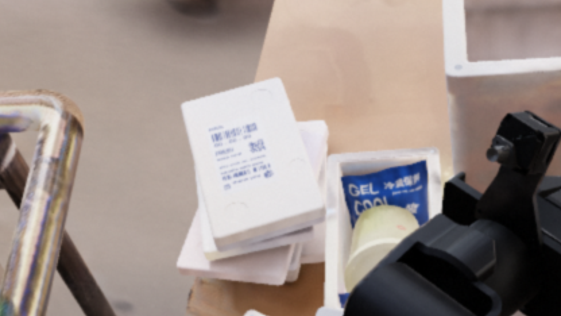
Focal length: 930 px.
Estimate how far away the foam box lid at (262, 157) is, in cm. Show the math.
Real size ≈ 14.4 cm
Edges: (198, 175), (304, 146)
Apparent size = √((304 − 198)² + (175 − 146)²) = 110 px
Distance from the camera = focal length × real size ÷ apparent size = 930 × 14.4 ÷ 110 = 121.7 cm
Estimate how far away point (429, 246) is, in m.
0.522
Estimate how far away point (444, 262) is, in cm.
51.4
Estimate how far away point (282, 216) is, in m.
1.157
